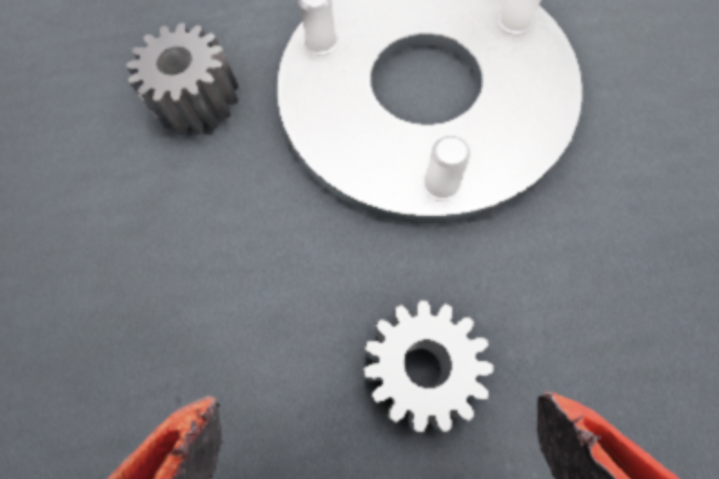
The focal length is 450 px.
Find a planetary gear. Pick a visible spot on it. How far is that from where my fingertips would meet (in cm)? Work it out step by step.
Where the fingertips would meet: pixel (380, 438), depth ≈ 9.6 cm
Planetary gear: pixel (411, 398), depth ≈ 14.4 cm
Forward = object depth - fingertip depth = 14.4 - 9.6 = 4.8 cm
Right of the fingertips ≈ 1.3 cm
Down from the fingertips ≈ 0.8 cm
Straight-line distance = √(forward² + right² + down²) = √(4.8² + 1.3² + 0.8²) = 5.0 cm
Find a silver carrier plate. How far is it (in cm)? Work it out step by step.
Location: (325, 89)
Edge pixels: (278, 96), (582, 91)
Span in pixels = √((582 - 278)² + (96 - 91)²) = 304 px
Actual span ≈ 13.6 cm
Distance from the camera = focal length × actual span / span in pixels = 450 × 13.6 / 304 = 20.1 cm
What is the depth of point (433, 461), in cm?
16.1
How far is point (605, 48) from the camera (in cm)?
21.6
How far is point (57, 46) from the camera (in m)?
0.235
